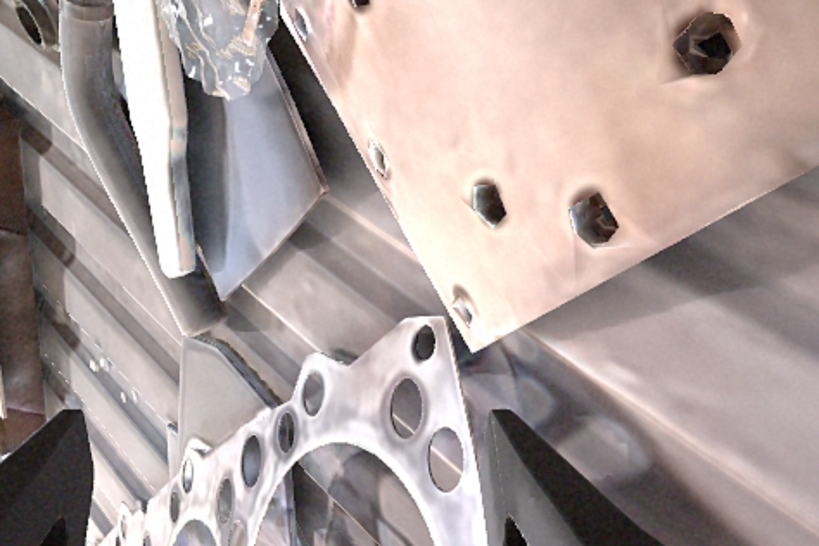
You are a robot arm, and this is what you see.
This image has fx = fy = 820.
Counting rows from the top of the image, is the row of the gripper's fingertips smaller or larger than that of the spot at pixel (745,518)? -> smaller
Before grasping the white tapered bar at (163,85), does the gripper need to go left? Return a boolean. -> true
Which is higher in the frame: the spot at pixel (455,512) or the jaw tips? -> the jaw tips
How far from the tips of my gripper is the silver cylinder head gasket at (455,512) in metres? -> 0.179
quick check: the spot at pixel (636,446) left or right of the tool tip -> right
